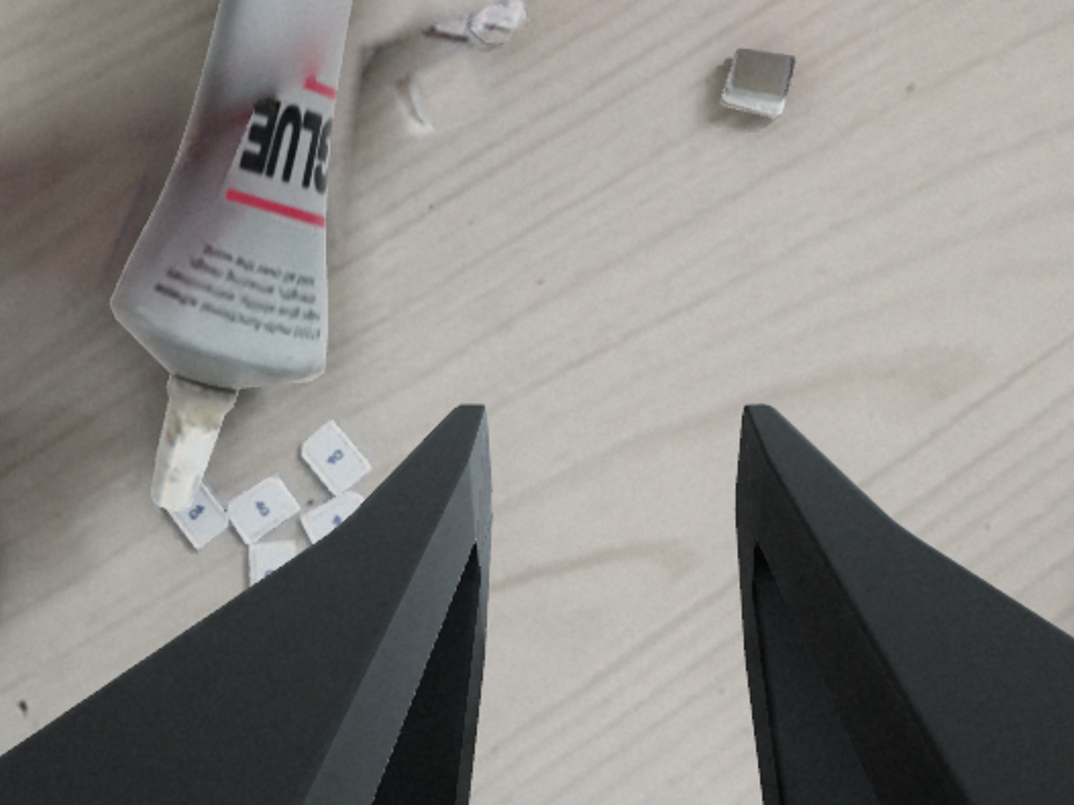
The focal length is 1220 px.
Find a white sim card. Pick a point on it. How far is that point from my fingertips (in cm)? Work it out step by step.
Where the fingertips would meet: pixel (614, 452), depth ~ 12.8 cm
White sim card: pixel (345, 471), depth ~ 23.4 cm
Ahead = object depth - fingertip depth = 23.4 - 12.8 = 10.6 cm
Right of the fingertips ~ -5.0 cm
Down from the fingertips ~ 1.1 cm
Distance = sqrt(ahead**2 + right**2 + down**2) = sqrt(10.6**2 + (-5.0)**2 + 1.1**2) = 11.8 cm
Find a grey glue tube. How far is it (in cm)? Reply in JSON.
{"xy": [233, 306], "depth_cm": 19.6}
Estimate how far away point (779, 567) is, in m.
0.102
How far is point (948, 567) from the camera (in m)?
0.084
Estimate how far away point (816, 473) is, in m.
0.103
